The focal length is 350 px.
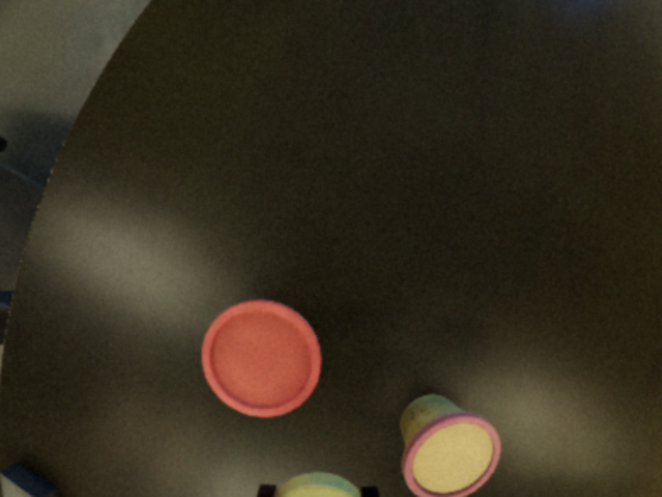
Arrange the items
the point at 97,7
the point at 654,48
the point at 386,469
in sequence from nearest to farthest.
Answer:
the point at 386,469 < the point at 654,48 < the point at 97,7

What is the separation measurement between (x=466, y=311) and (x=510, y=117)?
0.141 meters

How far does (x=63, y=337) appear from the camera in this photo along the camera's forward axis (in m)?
0.202

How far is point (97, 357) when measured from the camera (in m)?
0.203

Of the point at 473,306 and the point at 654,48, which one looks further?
the point at 654,48

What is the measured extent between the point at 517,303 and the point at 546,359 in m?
0.050

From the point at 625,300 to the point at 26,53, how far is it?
194.1 centimetres

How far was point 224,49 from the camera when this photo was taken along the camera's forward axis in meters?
0.218

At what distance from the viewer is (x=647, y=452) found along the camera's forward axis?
0.207m

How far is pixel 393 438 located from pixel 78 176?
0.939ft

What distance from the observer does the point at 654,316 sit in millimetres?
215

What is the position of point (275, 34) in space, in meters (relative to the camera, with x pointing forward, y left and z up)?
(0.220, 0.039, 0.153)

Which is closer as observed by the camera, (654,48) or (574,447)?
(574,447)

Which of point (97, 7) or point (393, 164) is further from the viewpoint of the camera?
point (97, 7)

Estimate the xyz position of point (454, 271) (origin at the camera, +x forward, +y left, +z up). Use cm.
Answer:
(21.3, -7.7, -1.4)

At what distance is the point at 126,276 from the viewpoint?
207mm

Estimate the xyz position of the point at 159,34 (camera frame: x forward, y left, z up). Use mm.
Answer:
(218, 132, 167)

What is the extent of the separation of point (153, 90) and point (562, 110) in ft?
1.014

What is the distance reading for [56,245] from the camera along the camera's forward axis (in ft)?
0.677

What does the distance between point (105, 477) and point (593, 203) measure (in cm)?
43.3

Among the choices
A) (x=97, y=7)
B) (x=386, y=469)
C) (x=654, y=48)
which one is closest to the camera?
(x=386, y=469)

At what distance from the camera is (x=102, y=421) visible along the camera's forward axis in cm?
20.0

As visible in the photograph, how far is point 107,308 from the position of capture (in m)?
0.205
